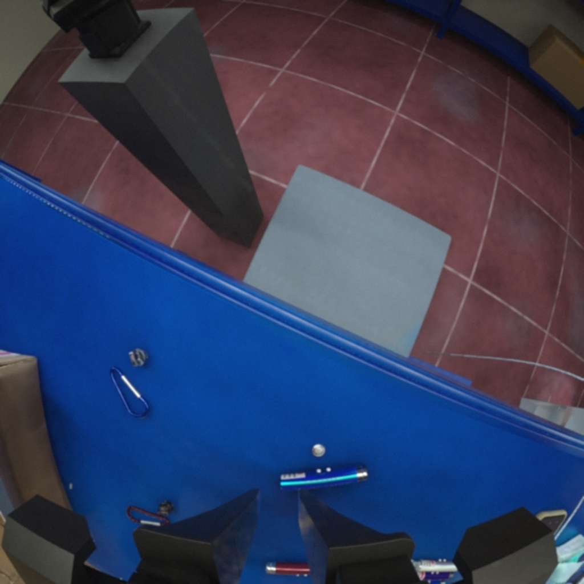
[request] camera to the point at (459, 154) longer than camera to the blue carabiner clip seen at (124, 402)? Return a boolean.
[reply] true
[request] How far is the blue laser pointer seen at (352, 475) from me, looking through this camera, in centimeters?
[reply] About 17.2 cm.
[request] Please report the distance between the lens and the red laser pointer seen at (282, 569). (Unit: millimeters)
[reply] About 167 mm from the camera.
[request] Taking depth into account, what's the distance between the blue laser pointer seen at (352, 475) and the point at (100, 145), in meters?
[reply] About 1.665 m apart.
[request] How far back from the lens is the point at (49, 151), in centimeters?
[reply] 113.7 cm or so.
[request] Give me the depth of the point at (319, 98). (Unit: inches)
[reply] About 44.5 in from the camera.
